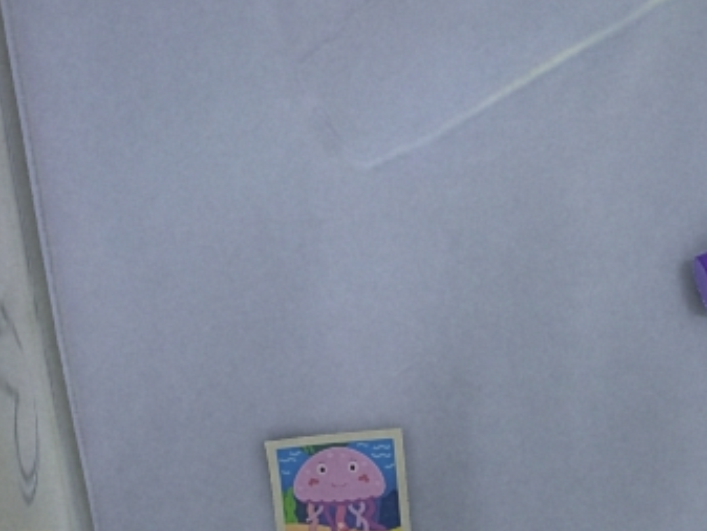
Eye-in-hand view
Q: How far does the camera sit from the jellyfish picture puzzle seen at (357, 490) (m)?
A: 0.400
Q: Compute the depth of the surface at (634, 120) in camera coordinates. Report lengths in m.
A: 0.386
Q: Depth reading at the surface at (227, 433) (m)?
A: 0.411
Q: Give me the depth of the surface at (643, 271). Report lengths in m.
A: 0.384
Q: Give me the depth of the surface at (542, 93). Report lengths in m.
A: 0.392
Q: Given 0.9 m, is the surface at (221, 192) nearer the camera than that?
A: Yes.
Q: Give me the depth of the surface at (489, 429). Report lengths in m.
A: 0.393
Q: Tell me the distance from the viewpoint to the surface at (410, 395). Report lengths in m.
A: 0.399
